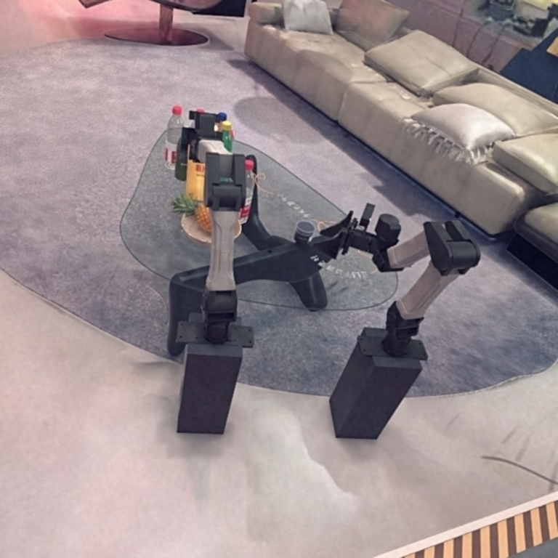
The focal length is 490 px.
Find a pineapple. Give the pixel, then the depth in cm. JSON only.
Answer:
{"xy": [204, 218], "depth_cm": 152.2}

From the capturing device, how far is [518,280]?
243.2 centimetres

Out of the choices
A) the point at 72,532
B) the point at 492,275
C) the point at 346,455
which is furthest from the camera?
the point at 492,275

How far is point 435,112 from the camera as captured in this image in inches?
104.81

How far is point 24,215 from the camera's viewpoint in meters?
2.027

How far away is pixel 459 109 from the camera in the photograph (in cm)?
265.7

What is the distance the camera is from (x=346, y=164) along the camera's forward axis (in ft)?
9.757

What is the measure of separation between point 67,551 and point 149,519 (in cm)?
19.7

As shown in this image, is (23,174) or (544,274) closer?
(23,174)

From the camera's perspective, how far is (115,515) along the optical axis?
125.9 cm

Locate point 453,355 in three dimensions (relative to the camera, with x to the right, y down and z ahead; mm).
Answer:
(696, 305, 1944)

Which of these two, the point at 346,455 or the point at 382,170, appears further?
the point at 382,170

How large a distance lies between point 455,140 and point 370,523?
196.7 centimetres

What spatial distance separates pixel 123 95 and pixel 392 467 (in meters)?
2.650

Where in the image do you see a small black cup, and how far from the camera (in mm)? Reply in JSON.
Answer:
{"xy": [303, 229], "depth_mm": 1607}

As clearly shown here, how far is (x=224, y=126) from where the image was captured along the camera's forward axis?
162.8 centimetres

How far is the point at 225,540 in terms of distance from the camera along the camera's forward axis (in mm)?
1270

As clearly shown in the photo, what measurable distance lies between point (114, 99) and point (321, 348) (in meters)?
2.112

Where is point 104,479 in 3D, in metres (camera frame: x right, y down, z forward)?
(-0.471, 0.542, 1.320)
